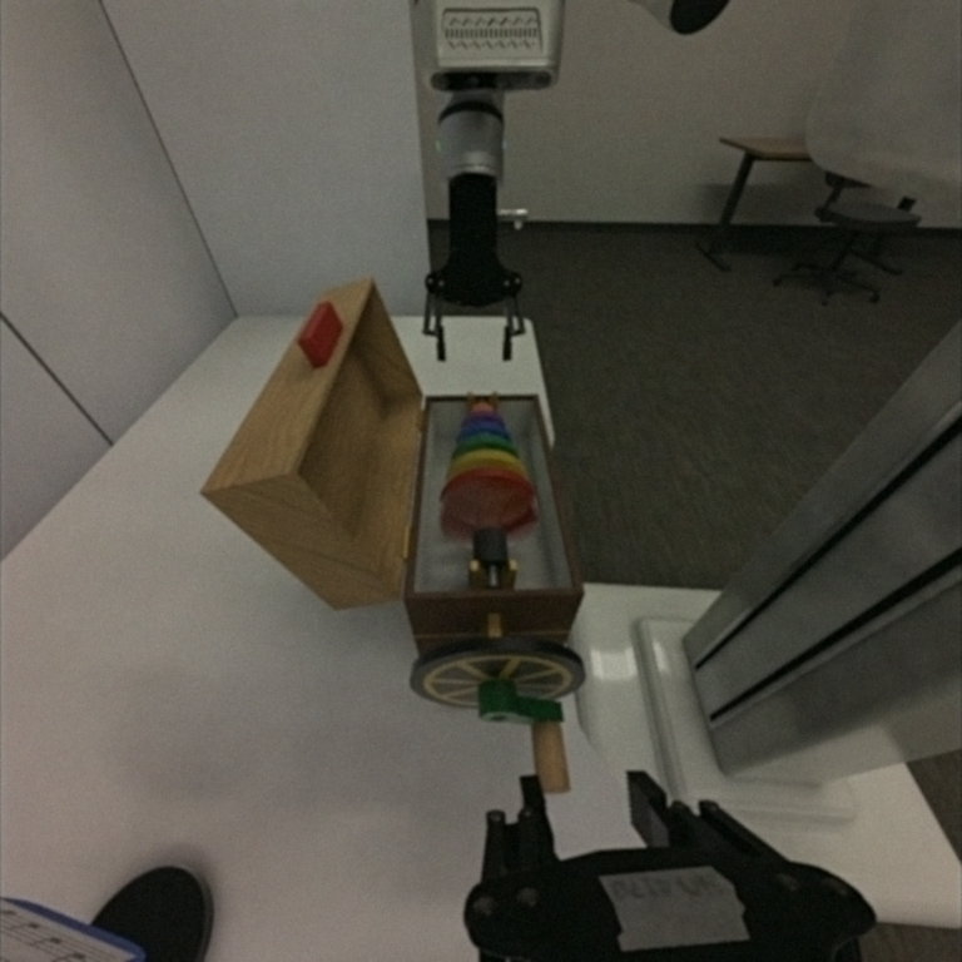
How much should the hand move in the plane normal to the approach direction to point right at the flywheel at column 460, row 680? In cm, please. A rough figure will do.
left by 5 centimeters, up by 3 centimeters

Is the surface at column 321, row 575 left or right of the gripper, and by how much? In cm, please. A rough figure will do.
left by 12 centimeters

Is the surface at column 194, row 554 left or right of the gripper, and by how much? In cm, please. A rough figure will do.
left by 34 centimeters

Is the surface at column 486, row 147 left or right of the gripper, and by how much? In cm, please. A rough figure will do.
left by 3 centimeters

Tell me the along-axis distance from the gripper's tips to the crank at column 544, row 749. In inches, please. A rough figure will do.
2 inches

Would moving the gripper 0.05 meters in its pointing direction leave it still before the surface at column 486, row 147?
yes

